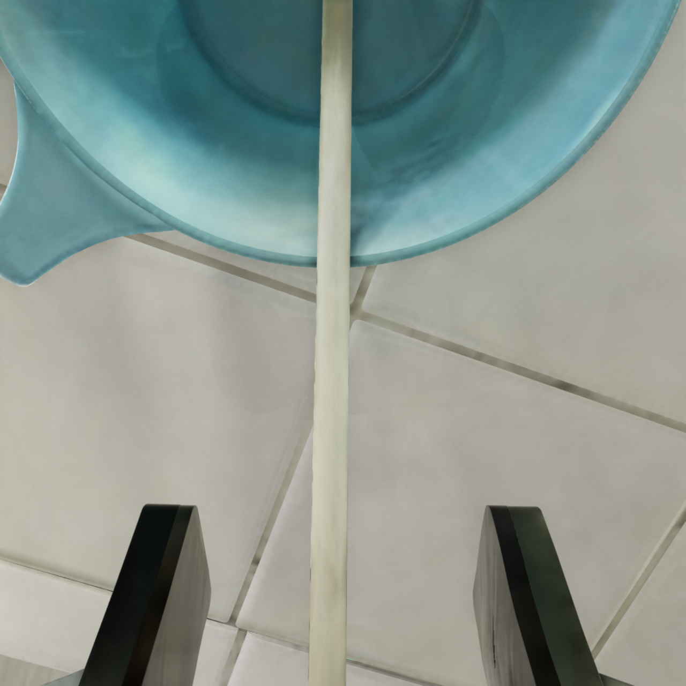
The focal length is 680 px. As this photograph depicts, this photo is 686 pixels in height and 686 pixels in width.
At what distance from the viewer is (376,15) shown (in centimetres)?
14.5

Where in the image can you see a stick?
(325, 558)

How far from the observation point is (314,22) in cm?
14.6

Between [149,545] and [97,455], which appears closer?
[149,545]

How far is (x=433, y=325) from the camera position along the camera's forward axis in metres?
0.18

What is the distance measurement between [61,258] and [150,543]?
46 mm

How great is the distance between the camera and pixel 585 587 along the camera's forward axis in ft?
0.68

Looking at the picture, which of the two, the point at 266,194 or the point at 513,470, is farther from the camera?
the point at 513,470

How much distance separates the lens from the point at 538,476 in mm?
193

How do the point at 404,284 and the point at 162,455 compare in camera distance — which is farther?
the point at 162,455

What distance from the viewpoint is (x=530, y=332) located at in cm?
17.7

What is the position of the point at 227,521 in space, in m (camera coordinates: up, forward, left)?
(-0.053, 0.200, 0.034)

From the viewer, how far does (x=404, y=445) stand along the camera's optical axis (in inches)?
7.47

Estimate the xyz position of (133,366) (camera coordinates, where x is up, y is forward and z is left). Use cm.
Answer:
(-0.6, 18.2, 5.6)

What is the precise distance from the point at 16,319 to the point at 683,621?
0.22 meters

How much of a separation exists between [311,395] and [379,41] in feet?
0.29

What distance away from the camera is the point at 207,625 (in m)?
0.21

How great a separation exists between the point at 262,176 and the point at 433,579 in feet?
0.46
